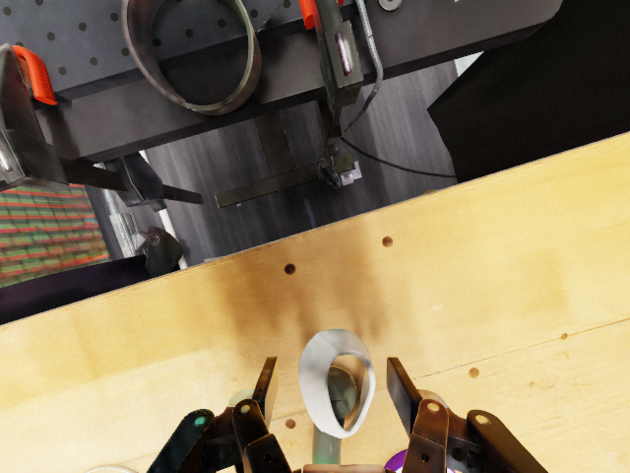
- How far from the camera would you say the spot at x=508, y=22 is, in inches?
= 7
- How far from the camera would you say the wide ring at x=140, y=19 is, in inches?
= 6
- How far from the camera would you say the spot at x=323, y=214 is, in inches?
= 41
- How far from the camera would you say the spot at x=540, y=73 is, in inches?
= 22
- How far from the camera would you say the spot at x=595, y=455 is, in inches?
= 7
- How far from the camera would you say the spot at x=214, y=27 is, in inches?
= 7
